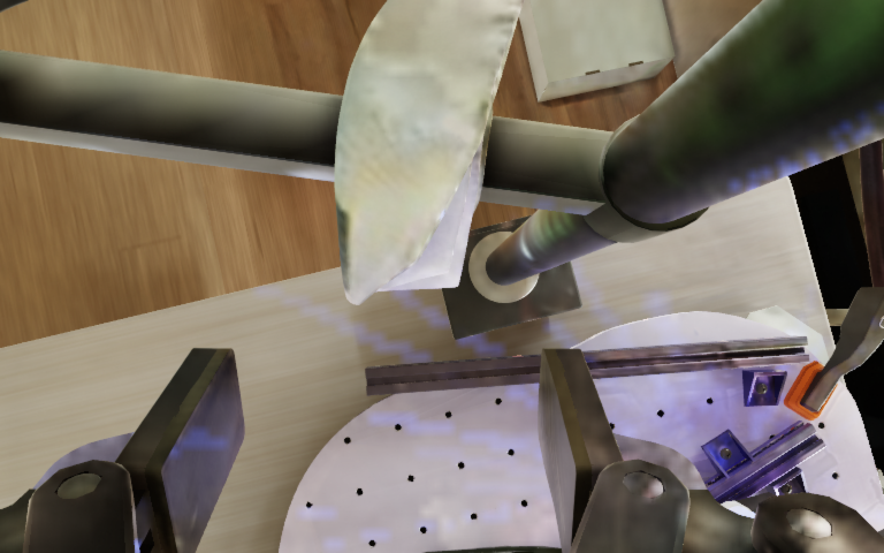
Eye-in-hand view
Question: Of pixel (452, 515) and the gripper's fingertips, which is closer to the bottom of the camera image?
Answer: pixel (452, 515)

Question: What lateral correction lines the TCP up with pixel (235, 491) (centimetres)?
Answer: 14.8 cm left

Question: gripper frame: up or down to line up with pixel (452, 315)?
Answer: down

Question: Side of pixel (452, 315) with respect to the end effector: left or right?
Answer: right

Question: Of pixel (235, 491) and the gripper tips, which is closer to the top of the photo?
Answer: the gripper tips

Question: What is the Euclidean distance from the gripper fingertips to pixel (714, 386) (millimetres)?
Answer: 441 mm

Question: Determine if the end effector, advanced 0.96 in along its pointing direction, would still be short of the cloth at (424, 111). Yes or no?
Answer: yes

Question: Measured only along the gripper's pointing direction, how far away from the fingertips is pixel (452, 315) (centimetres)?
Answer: 33.1 cm

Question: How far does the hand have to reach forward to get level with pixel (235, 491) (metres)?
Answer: 0.289 m

